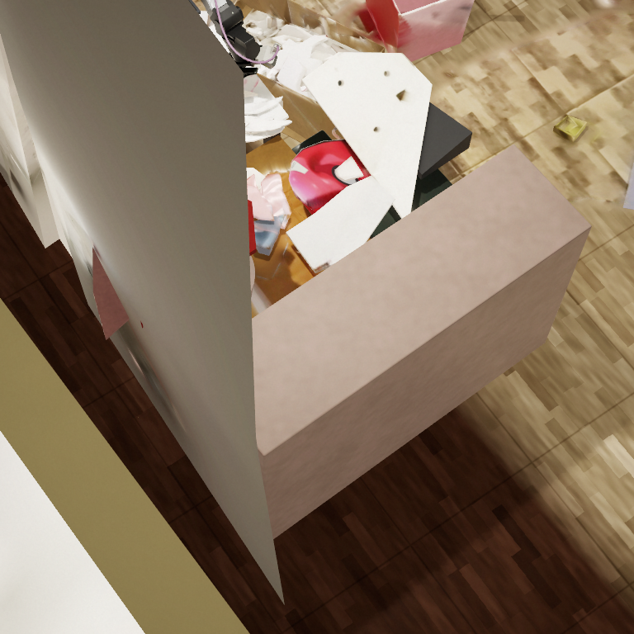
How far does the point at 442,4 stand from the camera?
196.05 inches

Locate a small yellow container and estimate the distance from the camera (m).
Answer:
[570,123], 5.149 m

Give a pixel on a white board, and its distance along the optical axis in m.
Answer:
(358, 102), 4.457 m

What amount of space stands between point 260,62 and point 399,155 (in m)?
0.502

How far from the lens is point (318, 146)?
4.440 meters

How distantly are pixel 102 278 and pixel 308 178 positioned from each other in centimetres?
73.5

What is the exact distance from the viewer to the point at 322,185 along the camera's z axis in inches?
172.65

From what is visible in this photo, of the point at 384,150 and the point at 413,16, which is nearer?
the point at 384,150

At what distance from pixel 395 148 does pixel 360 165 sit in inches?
4.87

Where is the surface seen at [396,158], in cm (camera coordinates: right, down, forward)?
(24.1, -47.8, 437.2)

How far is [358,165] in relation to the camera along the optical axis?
442.3 centimetres

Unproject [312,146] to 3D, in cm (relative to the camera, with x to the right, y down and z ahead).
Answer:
(-1.4, -52.3, 444.1)

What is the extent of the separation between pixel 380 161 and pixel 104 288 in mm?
943

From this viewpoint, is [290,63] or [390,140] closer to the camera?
[390,140]

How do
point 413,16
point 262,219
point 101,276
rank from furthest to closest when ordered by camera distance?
point 413,16
point 262,219
point 101,276

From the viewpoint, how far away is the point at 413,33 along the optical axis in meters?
5.067

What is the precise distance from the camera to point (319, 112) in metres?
4.913

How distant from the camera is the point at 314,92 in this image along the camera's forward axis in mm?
4507

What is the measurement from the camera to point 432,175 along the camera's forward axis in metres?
4.481
